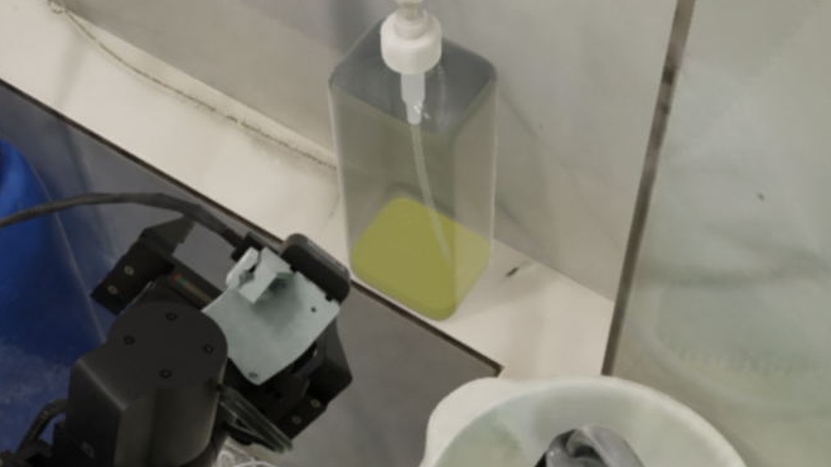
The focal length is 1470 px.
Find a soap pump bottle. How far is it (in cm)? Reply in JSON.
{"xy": [392, 150], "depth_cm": 86.0}
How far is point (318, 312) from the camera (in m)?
0.77
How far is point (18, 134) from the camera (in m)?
1.19
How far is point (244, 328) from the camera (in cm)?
77.4
